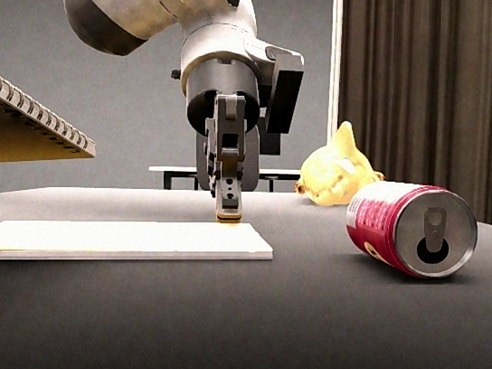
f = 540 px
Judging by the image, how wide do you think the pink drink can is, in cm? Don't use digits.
five centimetres

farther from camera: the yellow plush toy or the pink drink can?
the yellow plush toy

